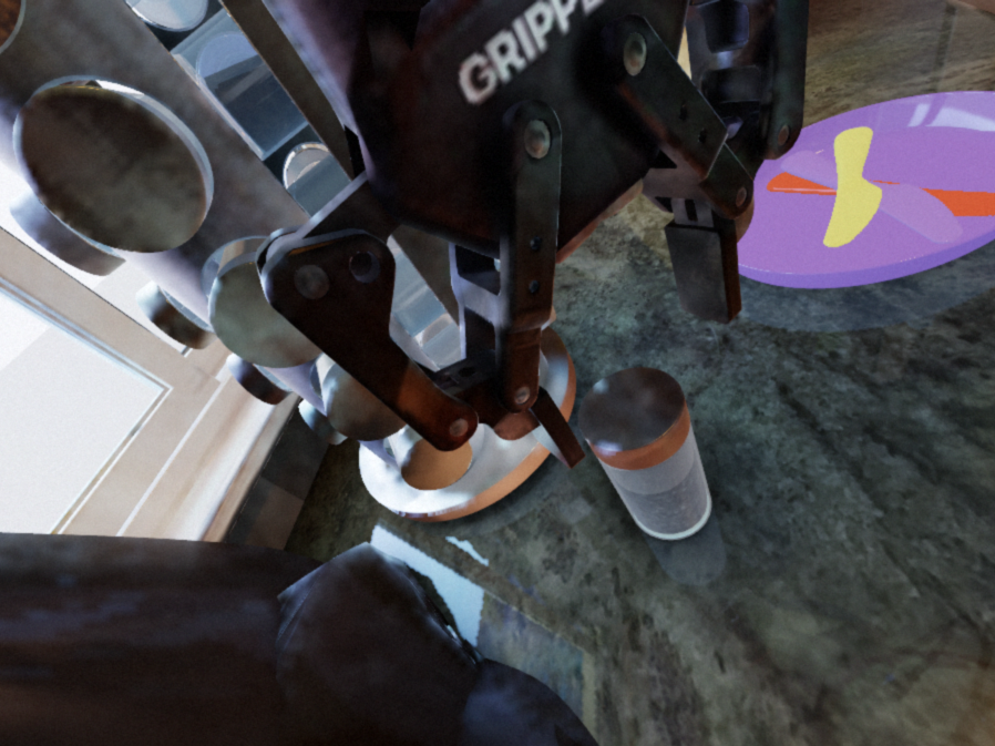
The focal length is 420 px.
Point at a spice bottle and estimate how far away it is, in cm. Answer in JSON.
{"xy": [656, 496], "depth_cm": 18.5}
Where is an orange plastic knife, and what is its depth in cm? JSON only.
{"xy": [977, 201], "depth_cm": 22.8}
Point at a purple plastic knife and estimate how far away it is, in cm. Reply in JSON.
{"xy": [916, 216], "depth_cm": 23.4}
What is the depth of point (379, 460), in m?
0.34
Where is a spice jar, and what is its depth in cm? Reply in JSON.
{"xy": [150, 197], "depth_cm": 12.9}
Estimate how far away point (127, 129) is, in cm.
12.0
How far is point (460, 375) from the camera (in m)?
0.12
